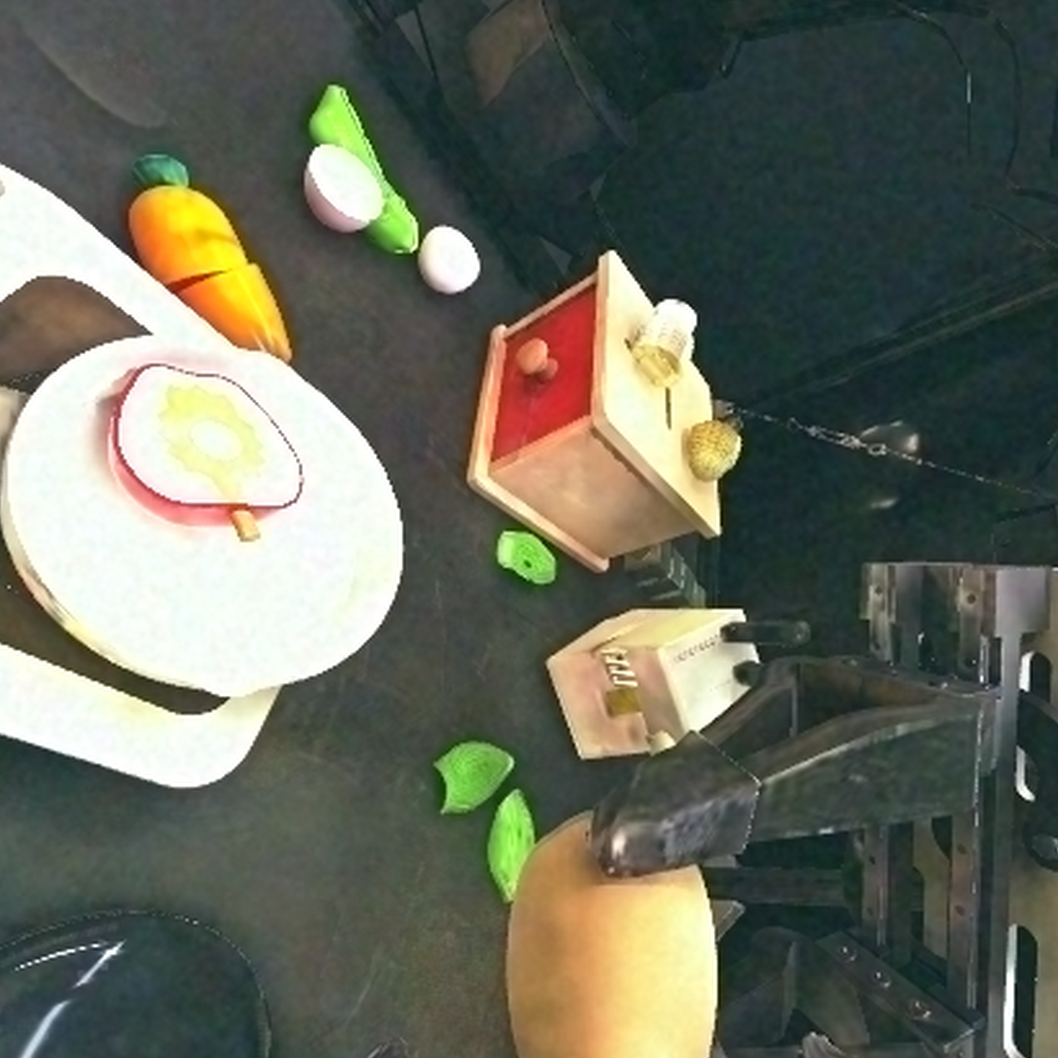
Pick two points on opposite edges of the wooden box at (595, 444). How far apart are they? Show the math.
Physical size: about 19.2 cm
Opposite edges: (514, 325), (660, 541)
Size in pixels = sqrt((660 - 514)^2 + (541 - 325)^2) = 261 px
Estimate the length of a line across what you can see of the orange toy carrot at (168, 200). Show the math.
Physical size: about 5.2 cm
Opposite edges: (149, 155), (203, 281)
Size in pixels = sqrt((203 - 149)^2 + (281 - 155)^2) = 137 px
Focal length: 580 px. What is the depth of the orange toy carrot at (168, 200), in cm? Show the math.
Depth = focal length * physical size / size in pixels = 580 * 5.2 / 137 = 22.0 cm
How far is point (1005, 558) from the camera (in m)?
0.247
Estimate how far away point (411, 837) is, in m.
0.280
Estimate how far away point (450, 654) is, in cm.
32.8
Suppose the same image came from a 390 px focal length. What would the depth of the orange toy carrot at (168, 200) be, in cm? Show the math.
Depth = focal length * physical size / size in pixels = 390 * 5.2 / 137 = 14.8 cm
